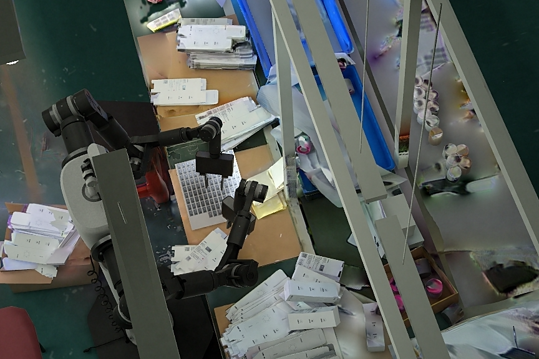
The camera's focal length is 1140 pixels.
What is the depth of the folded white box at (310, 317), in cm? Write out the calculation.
Physical size ≈ 18.3 cm
Edge pixels: (288, 320), (339, 315)
Size in pixels = √((339 - 288)² + (320 - 315)²) = 51 px
Distance = focal length · physical size / size in pixels = 1140 · 18.3 / 51 = 409.1 cm
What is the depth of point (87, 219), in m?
3.790
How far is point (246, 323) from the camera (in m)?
4.195
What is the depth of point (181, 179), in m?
4.540
